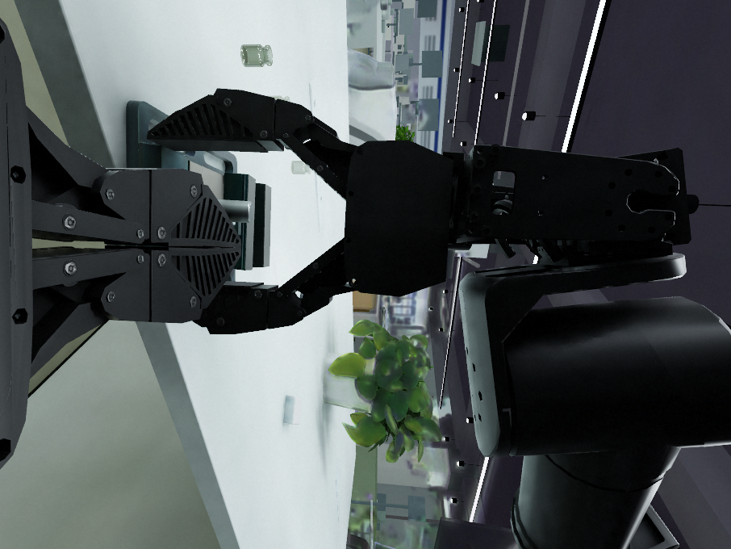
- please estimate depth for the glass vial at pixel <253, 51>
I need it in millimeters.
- 398 mm
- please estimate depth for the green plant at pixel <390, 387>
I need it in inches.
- 38.0 in
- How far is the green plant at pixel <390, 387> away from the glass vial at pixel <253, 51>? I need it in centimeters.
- 78.1 cm
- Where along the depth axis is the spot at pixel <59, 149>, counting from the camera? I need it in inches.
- 3.7 in
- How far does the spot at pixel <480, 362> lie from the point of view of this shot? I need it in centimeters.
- 20.1 cm
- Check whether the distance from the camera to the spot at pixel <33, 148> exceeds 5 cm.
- yes
